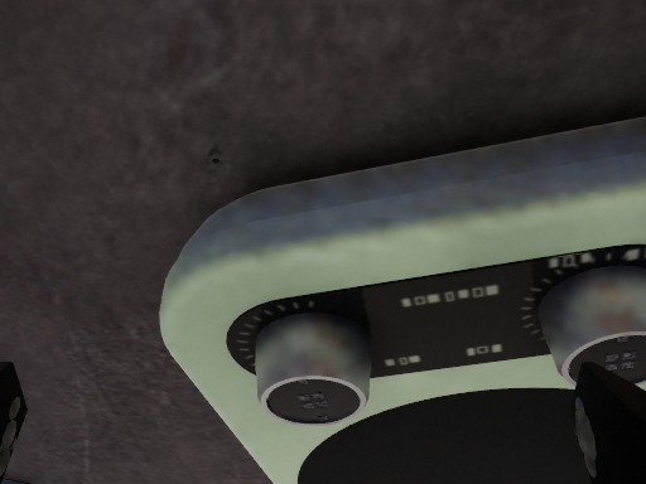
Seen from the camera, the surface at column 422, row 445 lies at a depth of 27 cm.
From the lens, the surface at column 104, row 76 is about 21 cm away.
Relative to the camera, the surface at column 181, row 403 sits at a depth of 36 cm.
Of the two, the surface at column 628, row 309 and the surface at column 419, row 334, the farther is the surface at column 419, row 334.
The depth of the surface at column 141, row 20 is 19 cm.
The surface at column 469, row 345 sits 21 cm from the camera.
